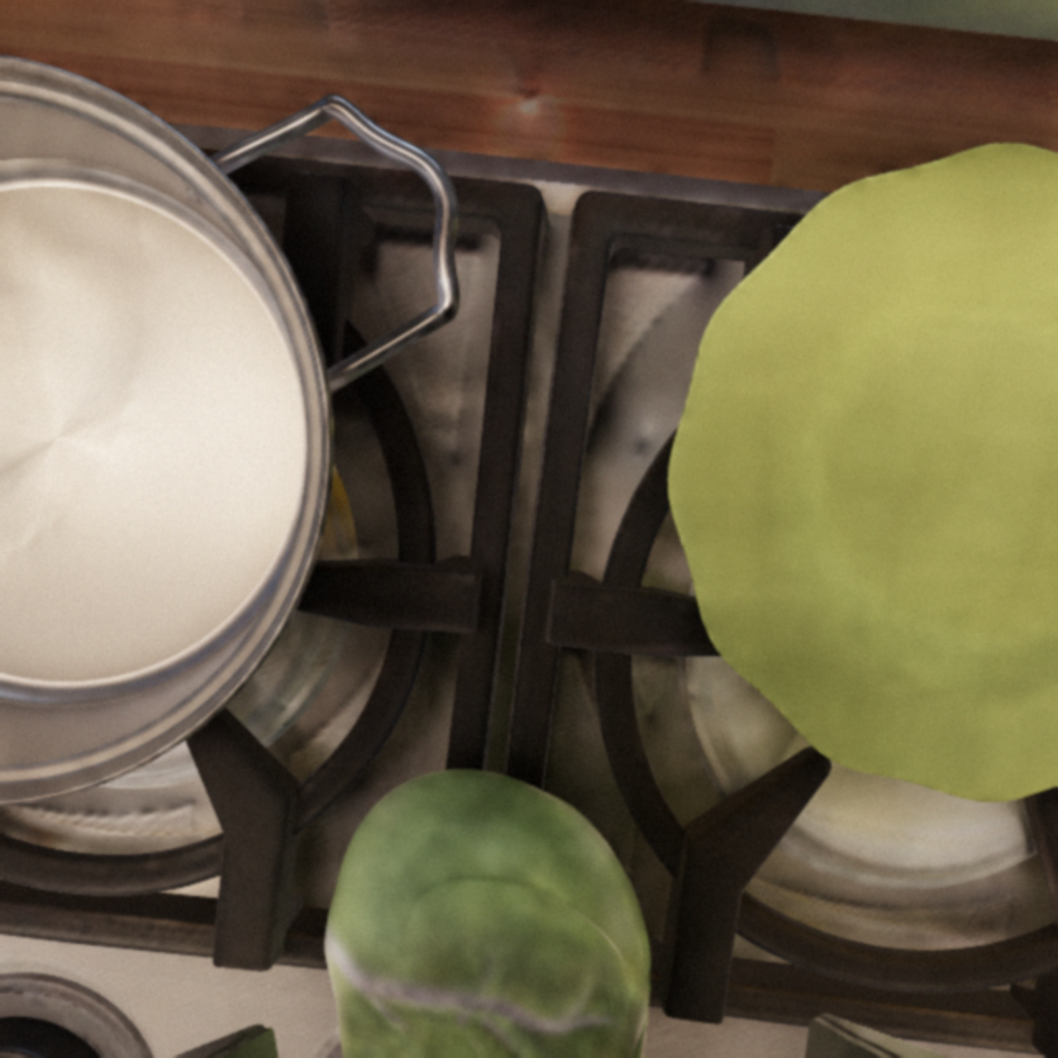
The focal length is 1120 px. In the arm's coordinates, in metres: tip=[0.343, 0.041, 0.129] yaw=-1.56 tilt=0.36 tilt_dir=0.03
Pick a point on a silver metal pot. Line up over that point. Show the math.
Silver metal pot: at (159, 481)
Where the gripper would land: (542, 927)
Error right in the image: about -0.058 m
Error up in the image: about 0.078 m
Image right, in the arm's axes = (cos(yaw), sin(yaw)) = (cos(-1.56), sin(-1.56)) = (0.011, -1.000)
Image up, in the arm's axes = (-sin(yaw), cos(yaw)) = (1.000, 0.011)
Move = error right * image right + error up * image up = -0.058 * (0.011, -1.000) + 0.078 * (1.000, 0.011) = (0.077, 0.059) m
Goal = tip + move = (0.343, 0.041) + (0.077, 0.059) = (0.420, 0.100) m
Length of the move = sqrt(0.077^2 + 0.059^2) = 0.097 m
Lined up already (within 0.02 m)? 0.097 >= 0.02, so no
